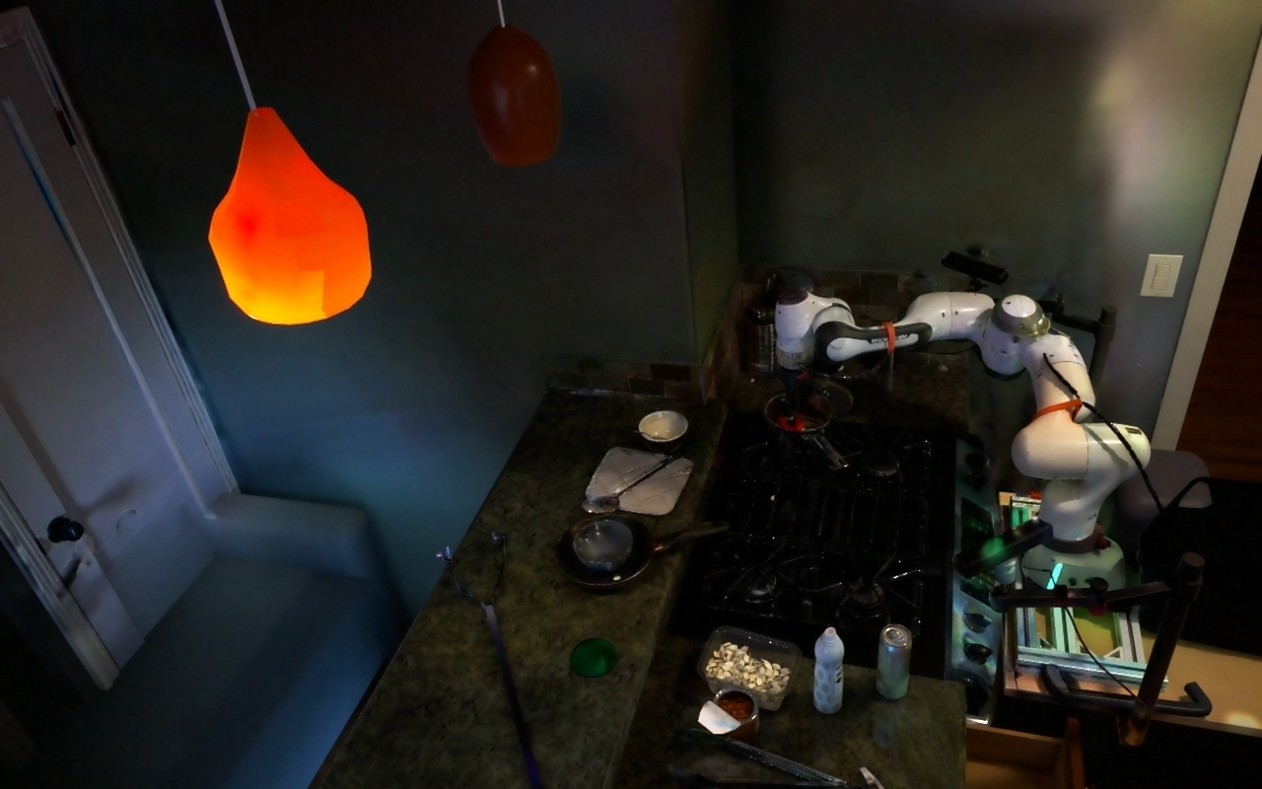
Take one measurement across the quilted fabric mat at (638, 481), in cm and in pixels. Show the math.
Physical size ≈ 20.8 cm
Endpoints: (594, 474), (682, 489)
Size in the image = √((682 - 594)² + (489 - 474)²) = 89 px
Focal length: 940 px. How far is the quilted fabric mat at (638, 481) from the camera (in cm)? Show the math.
Distance from the camera = focal length × physical size / size in the image = 940 × 20.8 / 89 = 219.7 cm
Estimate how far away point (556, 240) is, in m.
2.196
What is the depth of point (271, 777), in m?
2.546
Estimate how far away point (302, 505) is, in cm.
292.8
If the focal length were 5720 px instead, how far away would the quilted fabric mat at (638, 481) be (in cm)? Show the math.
Distance from the camera = focal length × physical size / size in the image = 5720 × 20.8 / 89 = 1336.8 cm
